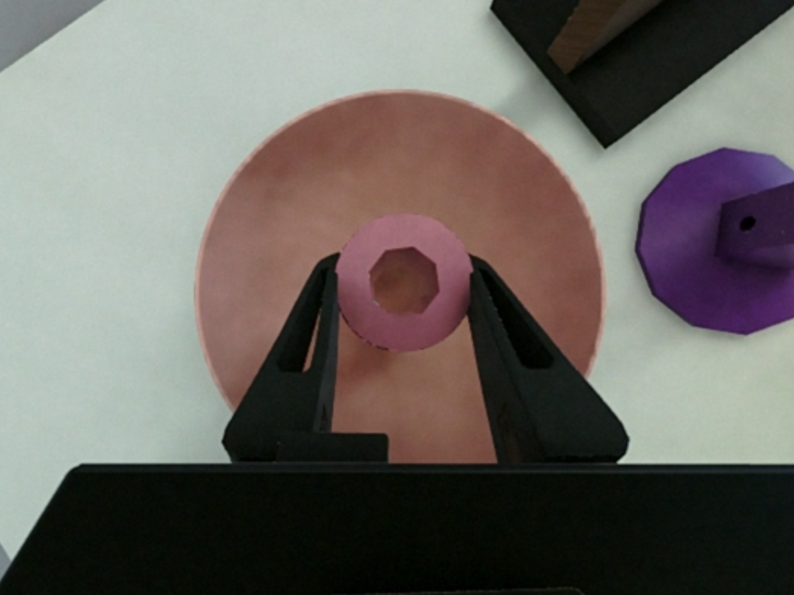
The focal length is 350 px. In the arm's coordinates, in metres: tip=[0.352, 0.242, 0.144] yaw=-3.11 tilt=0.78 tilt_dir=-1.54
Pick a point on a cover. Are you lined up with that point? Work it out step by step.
Cover: at (737, 277)
Where the gripper would land, going straight down: (393, 282)
Gap right in the image ≈ 0.175 m
Gap up in the image ≈ -0.001 m
Image right, in the arm's axes = (cos(yaw), sin(yaw)) = (cos(-3.11), sin(-3.11)) = (-1.000, -0.032)
Image up, in the arm's axes = (-sin(yaw), cos(yaw)) = (0.032, -1.000)
Move = gap right · image right + gap up · image up = 0.175 · (-1.000, -0.032) + (-0.001) · (0.032, -1.000) = (-0.175, -0.005) m
New position = tip + move = (0.352, 0.242) + (-0.175, -0.005) = (0.177, 0.237) m
Distance to move = √((-0.175)² + (-0.005)²) = 0.175 m
Lined up (within 0.02 m)? 0.175 ≥ 0.02, so no
